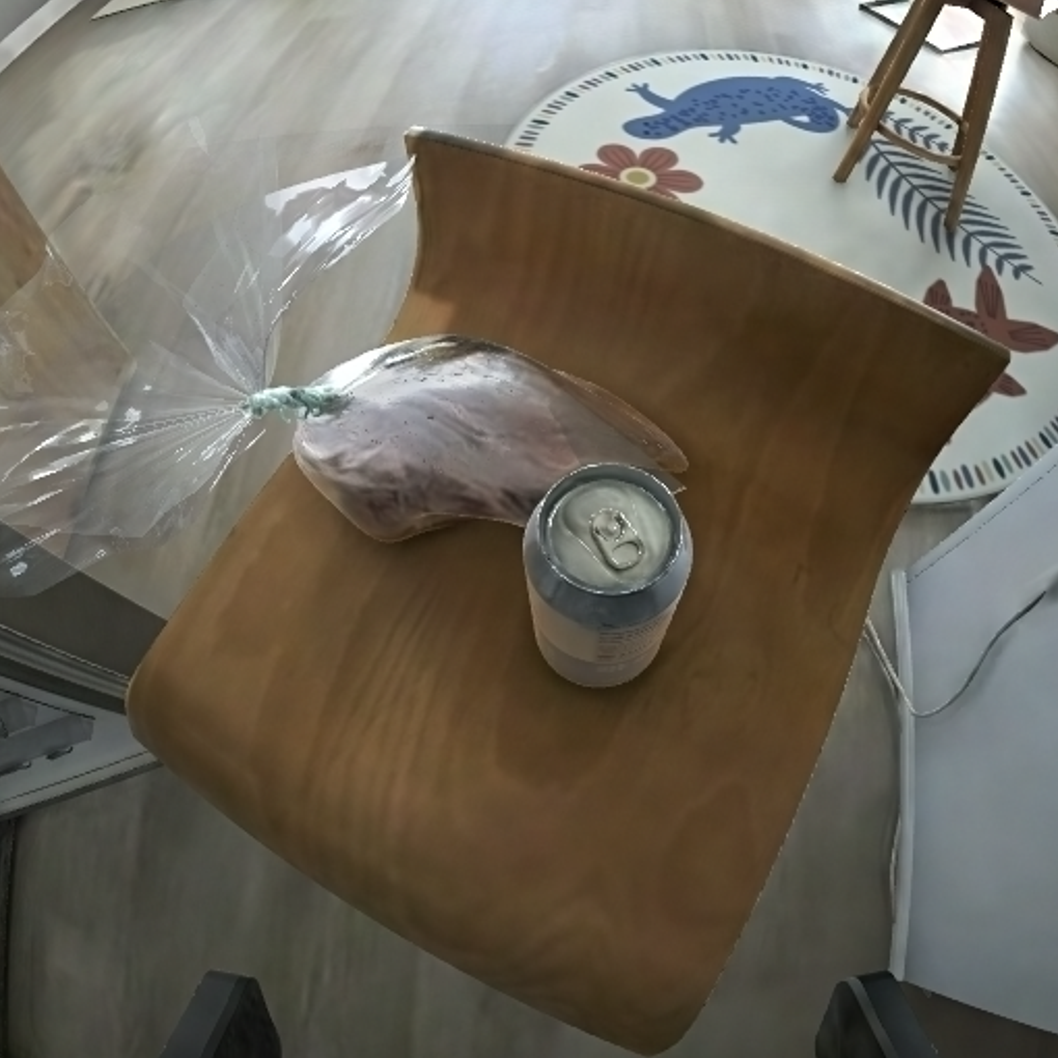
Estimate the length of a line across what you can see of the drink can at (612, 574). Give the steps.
True size ≈ 6.1 cm
Edge pixels: (524, 574), (688, 574)
Size in the image = 688 - 524 = 164 px
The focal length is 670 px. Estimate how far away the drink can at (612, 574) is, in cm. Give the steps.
Depth = focal length · true size / size in the image = 670 · 6.1 / 164 = 24.9 cm
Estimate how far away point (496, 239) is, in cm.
38.5
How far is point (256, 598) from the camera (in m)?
0.35
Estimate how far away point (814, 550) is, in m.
0.37
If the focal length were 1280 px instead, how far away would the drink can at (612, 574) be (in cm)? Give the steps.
Depth = focal length · true size / size in the image = 1280 · 6.1 / 164 = 47.6 cm
